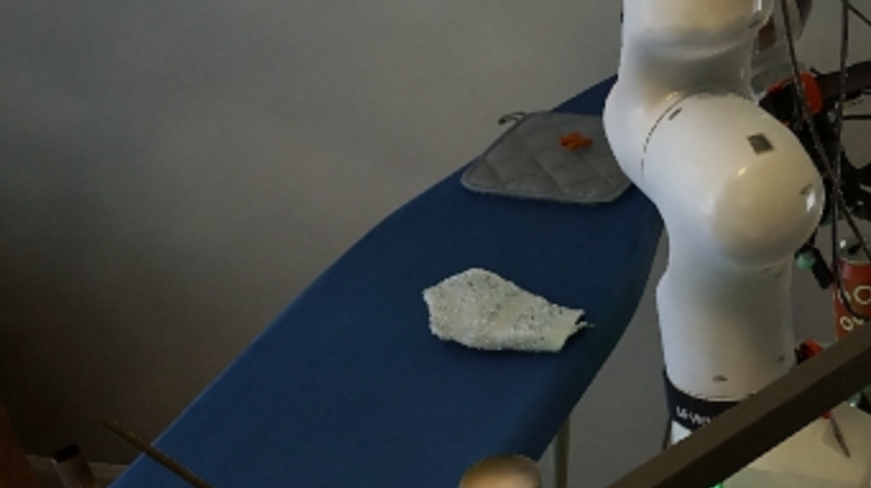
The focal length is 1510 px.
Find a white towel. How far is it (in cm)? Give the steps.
Position in the image: (463, 300)
Opposite edges: (421, 294), (576, 331)
Span in the image = √((576 - 421)² + (331 - 294)²) = 159 px
True span ≈ 15.8 cm
Depth = focal length × true span / span in the image = 1510 × 15.8 / 159 = 150.1 cm
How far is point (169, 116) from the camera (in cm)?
233.4
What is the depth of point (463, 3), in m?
2.064
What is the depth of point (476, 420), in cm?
141.2
